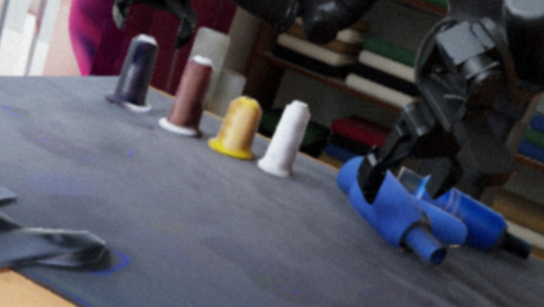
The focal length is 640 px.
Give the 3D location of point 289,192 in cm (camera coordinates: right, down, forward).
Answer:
(2.6, 5.8, 93.7)

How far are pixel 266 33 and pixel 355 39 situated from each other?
0.366 m

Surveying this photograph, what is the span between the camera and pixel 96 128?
91.1 centimetres

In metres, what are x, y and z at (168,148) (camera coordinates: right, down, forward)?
(-0.153, -0.007, 0.938)

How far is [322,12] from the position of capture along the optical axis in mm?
1372

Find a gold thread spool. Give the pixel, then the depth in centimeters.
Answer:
[234,134], 100.9 centimeters

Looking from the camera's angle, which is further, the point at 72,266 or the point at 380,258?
the point at 380,258

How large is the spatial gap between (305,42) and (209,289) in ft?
6.937

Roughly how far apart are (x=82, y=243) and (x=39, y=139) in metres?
0.294

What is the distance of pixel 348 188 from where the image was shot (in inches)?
38.51

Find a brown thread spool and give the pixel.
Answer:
(186,98)

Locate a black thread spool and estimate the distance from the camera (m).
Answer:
[143, 49], 1.056 m

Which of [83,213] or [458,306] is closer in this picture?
[83,213]

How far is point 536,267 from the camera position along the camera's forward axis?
101.3 centimetres

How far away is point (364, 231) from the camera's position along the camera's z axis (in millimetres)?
885

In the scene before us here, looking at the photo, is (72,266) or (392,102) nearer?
(72,266)

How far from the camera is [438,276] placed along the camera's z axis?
81.8cm

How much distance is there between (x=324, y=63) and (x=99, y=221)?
2031 millimetres

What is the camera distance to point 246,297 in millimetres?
584

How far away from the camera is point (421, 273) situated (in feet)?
2.644
